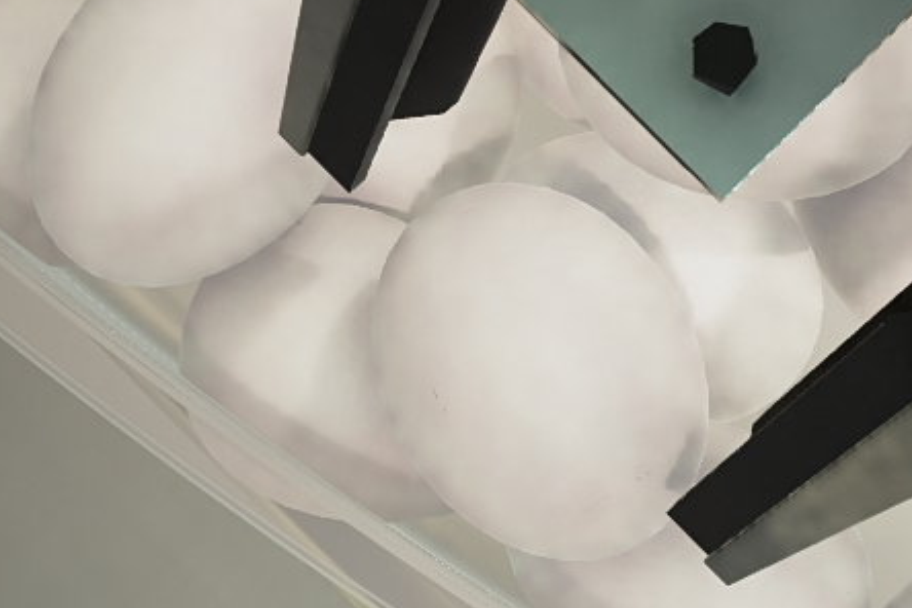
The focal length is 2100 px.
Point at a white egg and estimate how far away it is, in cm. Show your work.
Pixel: (553, 418)
Edges: (429, 205), (651, 538)
Size in the image = √((651 - 429)² + (538 - 205)²) = 400 px
Actual size ≈ 5.3 cm
Depth = focal length × actual size / size in the image = 2100 × 5.3 / 400 = 27.8 cm
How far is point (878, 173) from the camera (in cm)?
30.3
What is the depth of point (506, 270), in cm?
26.8
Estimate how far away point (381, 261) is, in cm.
30.3
